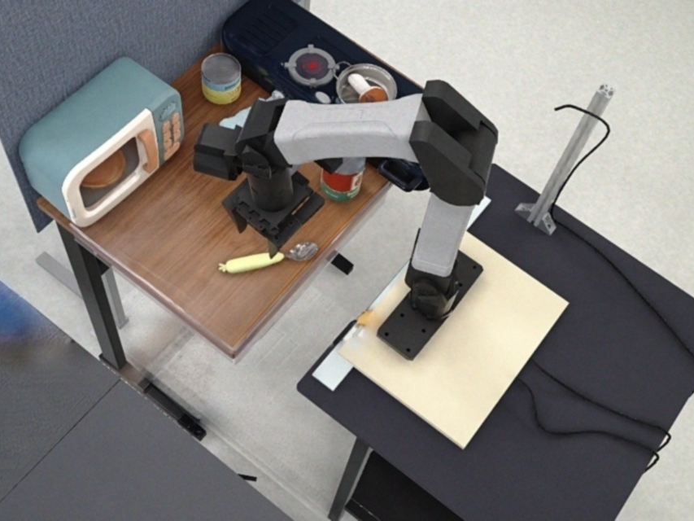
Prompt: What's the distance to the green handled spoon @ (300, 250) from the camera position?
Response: Roughly 1.46 meters from the viewpoint.

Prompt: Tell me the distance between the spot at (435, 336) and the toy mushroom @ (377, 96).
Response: Straight line: 0.40 meters.

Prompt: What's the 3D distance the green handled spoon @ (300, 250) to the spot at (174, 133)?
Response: 0.27 meters

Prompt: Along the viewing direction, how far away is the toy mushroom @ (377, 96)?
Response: Its depth is about 1.51 meters.

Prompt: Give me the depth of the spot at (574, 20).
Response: Somewhere near 2.67 meters.

